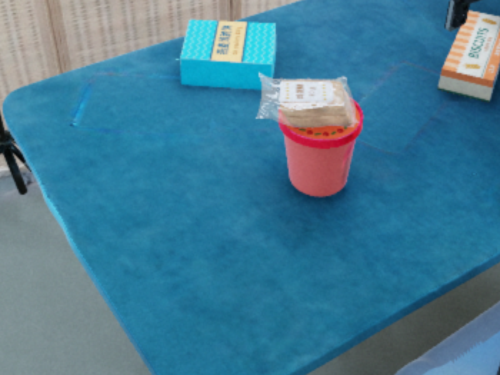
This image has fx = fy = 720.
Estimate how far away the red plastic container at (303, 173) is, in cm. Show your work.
True size ≈ 8.5 cm
Edge pixels: (288, 164), (349, 168)
Size in pixels = √((349 - 288)² + (168 - 164)²) = 61 px
Distance = focal length · true size / size in pixels = 720 · 8.5 / 61 = 100.3 cm
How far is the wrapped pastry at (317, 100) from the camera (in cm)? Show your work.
True size ≈ 12.7 cm
Edge pixels: (261, 99), (354, 102)
Size in pixels = √((354 - 261)² + (102 - 99)²) = 93 px
Distance = focal length · true size / size in pixels = 720 · 12.7 / 93 = 98.3 cm
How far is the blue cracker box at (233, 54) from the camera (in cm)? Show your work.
True size ≈ 15.9 cm
Edge pixels: (181, 52), (275, 57)
Size in pixels = √((275 - 181)² + (57 - 52)²) = 94 px
Distance = focal length · true size / size in pixels = 720 · 15.9 / 94 = 121.8 cm
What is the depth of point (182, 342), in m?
0.825
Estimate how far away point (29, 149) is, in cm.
109.4
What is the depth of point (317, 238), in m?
0.955
